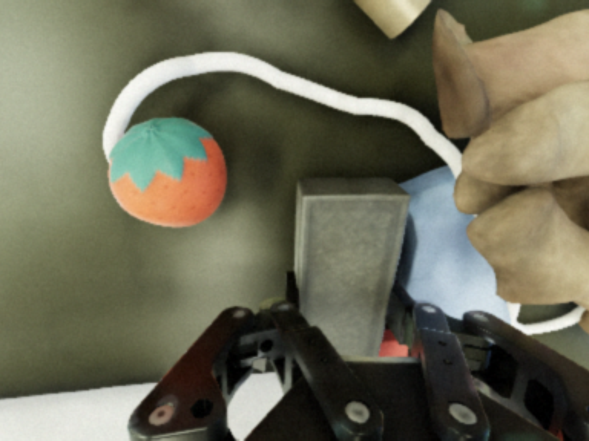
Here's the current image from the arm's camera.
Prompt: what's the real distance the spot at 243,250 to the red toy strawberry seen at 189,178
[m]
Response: Approx. 0.071 m

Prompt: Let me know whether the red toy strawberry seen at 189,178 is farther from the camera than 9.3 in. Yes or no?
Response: No

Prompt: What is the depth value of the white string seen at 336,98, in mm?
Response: Approx. 122 mm

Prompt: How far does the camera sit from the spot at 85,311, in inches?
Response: Approx. 6.9 in

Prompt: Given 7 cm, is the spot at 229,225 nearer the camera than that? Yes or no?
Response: No

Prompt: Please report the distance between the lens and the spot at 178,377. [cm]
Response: Approx. 8.2 cm

